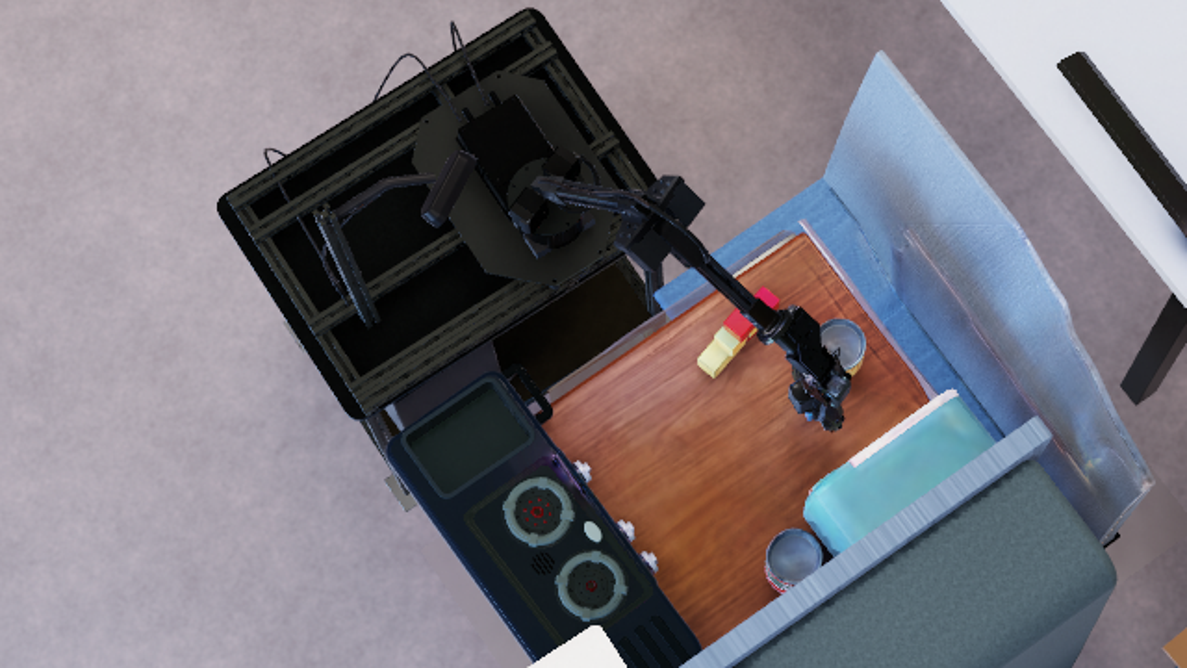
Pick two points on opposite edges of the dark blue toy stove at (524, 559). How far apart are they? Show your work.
Physical size ≈ 18.2 cm
Endpoints: (480, 590), (602, 505)
Size in pixels = √((602 − 480)² + (590 − 505)²) = 149 px
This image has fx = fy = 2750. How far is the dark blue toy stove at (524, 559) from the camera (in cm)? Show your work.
Depth = focal length × physical size ÷ size in pixels = 2750 × 18.2 ÷ 149 = 335.9 cm
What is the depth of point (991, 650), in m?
3.04
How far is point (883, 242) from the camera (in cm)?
369.4
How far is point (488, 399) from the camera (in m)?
3.43
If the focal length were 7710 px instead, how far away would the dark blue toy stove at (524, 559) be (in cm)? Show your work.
Depth = focal length × physical size ÷ size in pixels = 7710 × 18.2 ÷ 149 = 941.8 cm
